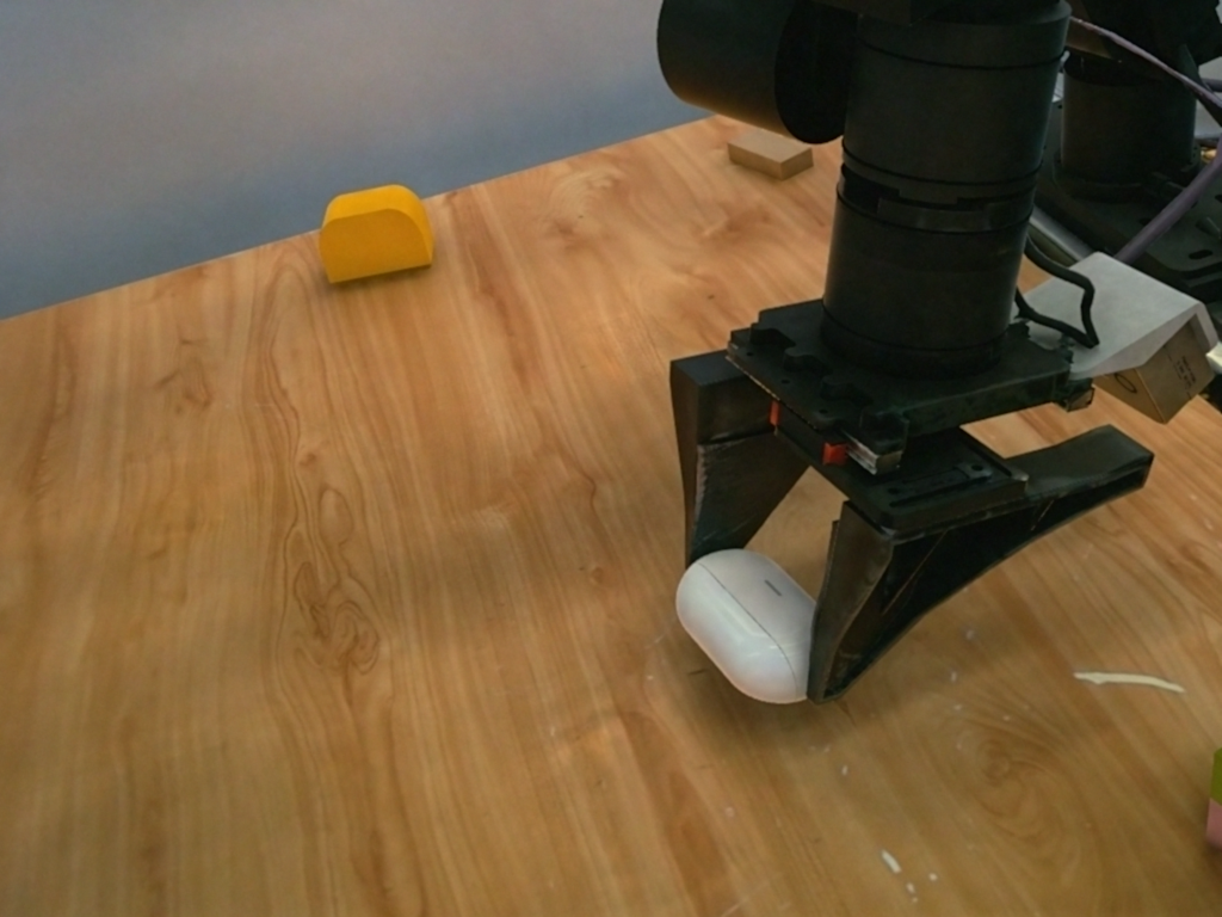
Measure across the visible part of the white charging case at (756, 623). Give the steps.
Real size: about 3.9 cm
Edge pixels: (716, 665), (797, 583)
Size in the image = sqrt((797 - 716)^2 + (665 - 583)^2) = 115 px
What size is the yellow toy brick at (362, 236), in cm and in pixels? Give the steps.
Real size: about 6.6 cm
Edge pixels: (318, 245), (429, 223)
Size in the image = sqrt((429 - 318)^2 + (245 - 223)^2) = 113 px
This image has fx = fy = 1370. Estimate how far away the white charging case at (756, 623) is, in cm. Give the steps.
Distance from the camera = focal length * real size / size in the image = 1370 * 3.9 / 115 = 46.5 cm
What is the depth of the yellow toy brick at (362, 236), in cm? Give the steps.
Distance from the camera = focal length * real size / size in the image = 1370 * 6.6 / 113 = 80.0 cm
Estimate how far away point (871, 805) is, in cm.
43.3
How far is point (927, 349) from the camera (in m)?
0.398
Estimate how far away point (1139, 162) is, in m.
0.658
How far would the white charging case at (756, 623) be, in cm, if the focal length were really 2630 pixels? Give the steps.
Distance from the camera = focal length * real size / size in the image = 2630 * 3.9 / 115 = 89.2 cm
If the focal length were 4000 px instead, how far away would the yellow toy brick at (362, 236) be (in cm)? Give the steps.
Distance from the camera = focal length * real size / size in the image = 4000 * 6.6 / 113 = 233.6 cm
